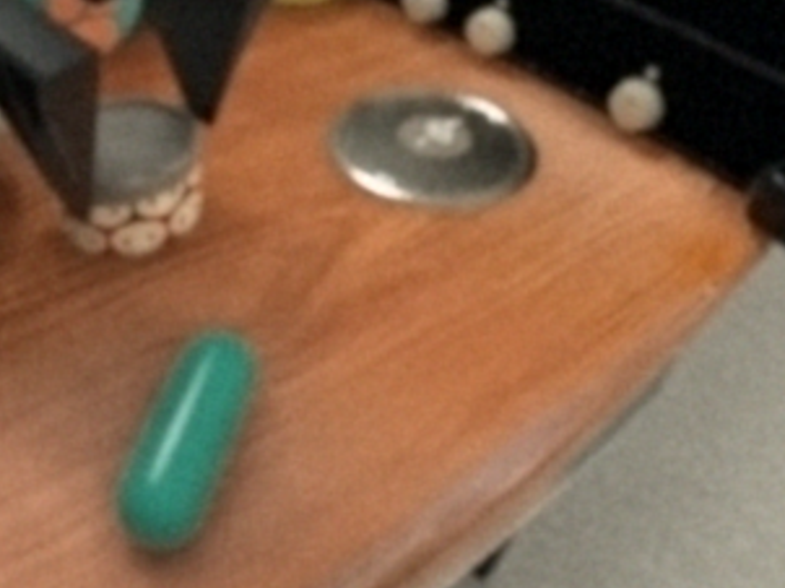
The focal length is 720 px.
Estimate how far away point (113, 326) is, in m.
0.24
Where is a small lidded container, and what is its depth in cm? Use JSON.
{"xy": [100, 238], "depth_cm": 26.6}
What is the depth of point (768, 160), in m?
0.31
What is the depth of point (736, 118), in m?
0.31
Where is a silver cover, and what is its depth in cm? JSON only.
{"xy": [430, 133], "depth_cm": 34.3}
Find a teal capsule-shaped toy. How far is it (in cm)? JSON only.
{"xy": [170, 461], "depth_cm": 17.7}
